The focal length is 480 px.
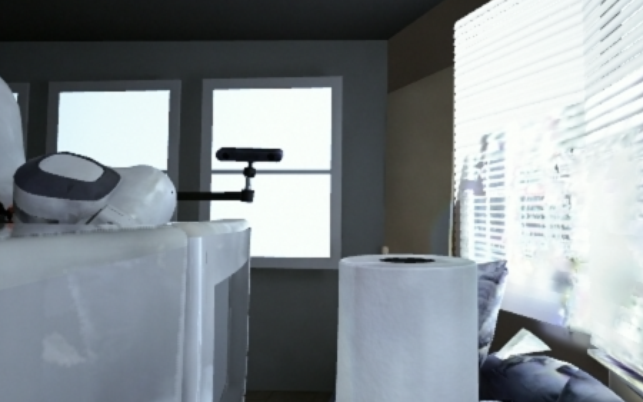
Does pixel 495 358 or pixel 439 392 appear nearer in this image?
pixel 439 392

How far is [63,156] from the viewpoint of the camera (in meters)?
0.626

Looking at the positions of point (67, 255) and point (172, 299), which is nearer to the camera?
point (67, 255)

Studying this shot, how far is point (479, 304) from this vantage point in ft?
4.978

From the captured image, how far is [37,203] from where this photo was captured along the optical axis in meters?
0.593

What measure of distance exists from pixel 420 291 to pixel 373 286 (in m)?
0.031

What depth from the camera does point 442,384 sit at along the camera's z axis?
295 mm

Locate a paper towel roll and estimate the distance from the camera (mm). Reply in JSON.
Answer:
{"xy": [423, 344], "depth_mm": 295}

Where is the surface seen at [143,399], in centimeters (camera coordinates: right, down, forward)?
(-9.2, 10.4, 26.7)

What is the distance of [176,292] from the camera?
317 millimetres

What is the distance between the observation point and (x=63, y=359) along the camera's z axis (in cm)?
18.7

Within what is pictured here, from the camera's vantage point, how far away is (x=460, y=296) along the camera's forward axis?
0.986 ft

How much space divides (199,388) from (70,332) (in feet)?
0.580

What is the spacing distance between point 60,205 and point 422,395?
0.490 m

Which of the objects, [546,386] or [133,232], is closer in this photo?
[133,232]

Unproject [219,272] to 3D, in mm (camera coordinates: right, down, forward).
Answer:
(-84, 60, 418)

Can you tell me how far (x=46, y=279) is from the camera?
17.4 cm

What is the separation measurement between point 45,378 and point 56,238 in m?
0.049
